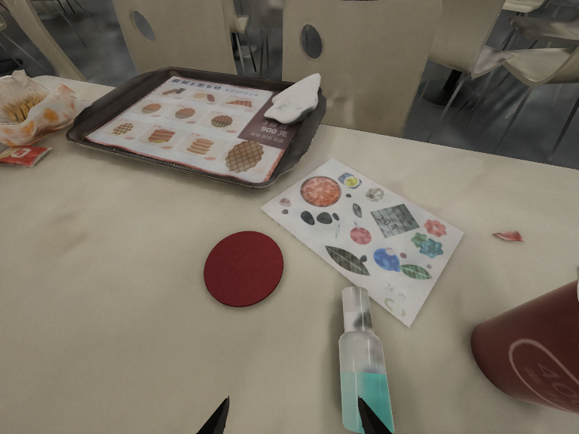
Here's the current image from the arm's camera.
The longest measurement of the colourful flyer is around 8.3 inches.
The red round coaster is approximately 3.6 inches in width.
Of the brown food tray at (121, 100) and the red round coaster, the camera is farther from the brown food tray.
